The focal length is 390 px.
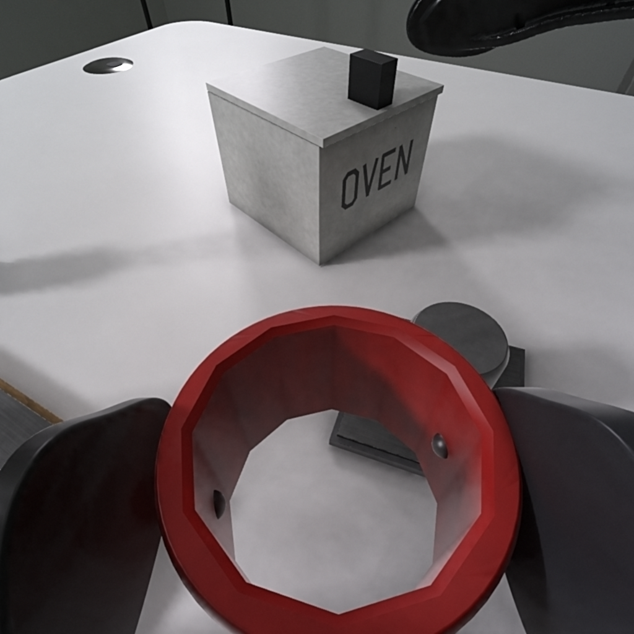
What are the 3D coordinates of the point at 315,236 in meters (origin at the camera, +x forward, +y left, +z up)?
(0.267, 0.001, 0.055)

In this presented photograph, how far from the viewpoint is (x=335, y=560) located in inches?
6.53

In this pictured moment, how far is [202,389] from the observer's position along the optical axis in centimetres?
7.4

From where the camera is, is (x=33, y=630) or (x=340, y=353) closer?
(x=33, y=630)

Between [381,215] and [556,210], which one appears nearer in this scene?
[381,215]

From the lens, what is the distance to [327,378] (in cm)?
10.1

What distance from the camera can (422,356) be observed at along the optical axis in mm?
80

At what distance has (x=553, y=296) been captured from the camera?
0.868 ft

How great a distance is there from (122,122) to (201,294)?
0.301m

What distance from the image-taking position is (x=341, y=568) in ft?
0.538

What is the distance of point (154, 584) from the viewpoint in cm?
16.1

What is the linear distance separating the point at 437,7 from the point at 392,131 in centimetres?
9.0

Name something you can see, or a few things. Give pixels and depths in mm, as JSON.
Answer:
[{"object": "oven", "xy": [343, 137], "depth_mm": 223}, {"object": "red cylindrical ring", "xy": [289, 352], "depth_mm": 89}]

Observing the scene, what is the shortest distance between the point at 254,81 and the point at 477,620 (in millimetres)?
318

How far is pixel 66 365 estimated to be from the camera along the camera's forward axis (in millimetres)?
230

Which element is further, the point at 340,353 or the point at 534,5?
the point at 534,5

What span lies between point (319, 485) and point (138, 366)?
0.409ft

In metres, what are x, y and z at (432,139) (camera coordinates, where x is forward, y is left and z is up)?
(0.412, -0.121, 0.186)
